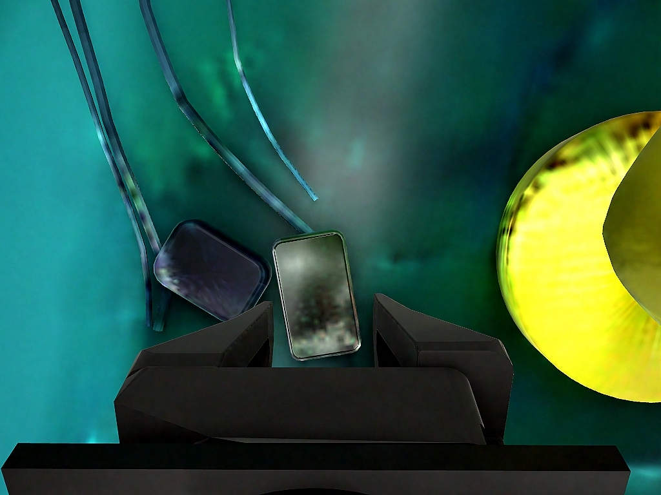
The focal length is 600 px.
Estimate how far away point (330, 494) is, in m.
0.098
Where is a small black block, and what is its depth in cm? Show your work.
Location: (200, 249)
Opposite edges: (165, 241), (259, 298)
Apparent span = sqrt((259 - 165)^2 + (298 - 241)^2) = 110 px
True span ≈ 3.7 cm
Depth = focal length * true span / apparent span = 600 * 3.7 / 110 = 20.2 cm
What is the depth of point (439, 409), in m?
0.111
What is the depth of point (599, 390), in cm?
19.6
